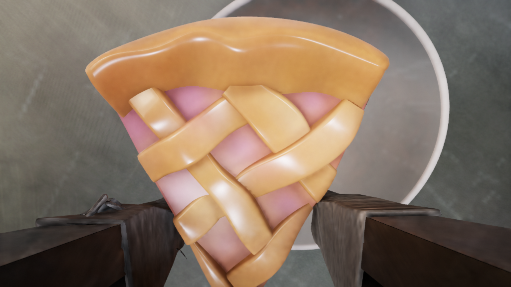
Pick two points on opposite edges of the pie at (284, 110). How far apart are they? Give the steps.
Physical size ≈ 5.2 cm
Opposite edges: (156, 185), (384, 53)
Size in the image = √((384 − 156)² + (185 − 53)²) = 263 px
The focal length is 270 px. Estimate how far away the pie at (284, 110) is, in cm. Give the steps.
Depth = focal length × physical size ÷ size in the image = 270 × 5.2 ÷ 263 = 5.3 cm
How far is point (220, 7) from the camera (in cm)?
20.4
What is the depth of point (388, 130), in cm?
15.8
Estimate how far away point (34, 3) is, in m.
0.20
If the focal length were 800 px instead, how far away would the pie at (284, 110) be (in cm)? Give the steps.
Depth = focal length × physical size ÷ size in the image = 800 × 5.2 ÷ 263 = 15.8 cm
